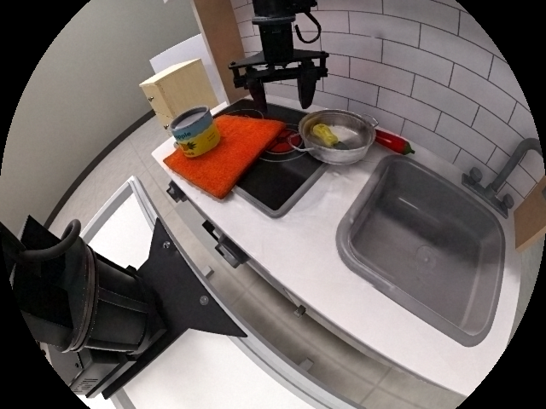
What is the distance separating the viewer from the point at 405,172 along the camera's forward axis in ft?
0.717

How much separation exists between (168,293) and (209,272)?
1.862 ft

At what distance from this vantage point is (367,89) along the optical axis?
0.748 ft

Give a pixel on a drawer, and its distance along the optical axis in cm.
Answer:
(159, 96), 56.2 cm

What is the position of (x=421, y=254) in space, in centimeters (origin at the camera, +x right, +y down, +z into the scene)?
(18.4, 6.2, 17.9)

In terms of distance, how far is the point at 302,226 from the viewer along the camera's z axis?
0.608ft

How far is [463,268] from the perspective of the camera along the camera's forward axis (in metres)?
0.148

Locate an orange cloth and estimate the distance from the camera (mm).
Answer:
[223, 174], 223 mm

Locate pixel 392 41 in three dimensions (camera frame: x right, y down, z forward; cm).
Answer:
(15.6, -21.3, 14.4)

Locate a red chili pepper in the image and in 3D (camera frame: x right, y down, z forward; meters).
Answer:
(391, 143), at (0.160, -0.083, 0.213)

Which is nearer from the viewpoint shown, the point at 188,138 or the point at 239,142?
the point at 188,138

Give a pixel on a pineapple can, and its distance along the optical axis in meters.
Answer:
[202, 137], 0.237 meters

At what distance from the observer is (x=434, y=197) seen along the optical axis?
19.9cm

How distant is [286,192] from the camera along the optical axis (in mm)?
203

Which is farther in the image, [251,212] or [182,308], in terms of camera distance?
[251,212]

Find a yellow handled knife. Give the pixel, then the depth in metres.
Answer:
(331,138), 0.221 metres

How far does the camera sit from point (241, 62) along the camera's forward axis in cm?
14.8

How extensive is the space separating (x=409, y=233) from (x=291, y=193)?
0.163 meters

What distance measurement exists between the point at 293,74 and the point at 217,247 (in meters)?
0.226

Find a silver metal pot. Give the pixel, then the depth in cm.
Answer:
(350, 123), 24.0 cm

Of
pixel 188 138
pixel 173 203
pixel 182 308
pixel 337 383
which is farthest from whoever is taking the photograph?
pixel 173 203

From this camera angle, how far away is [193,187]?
245mm

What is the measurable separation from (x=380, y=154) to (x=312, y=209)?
13.3 cm
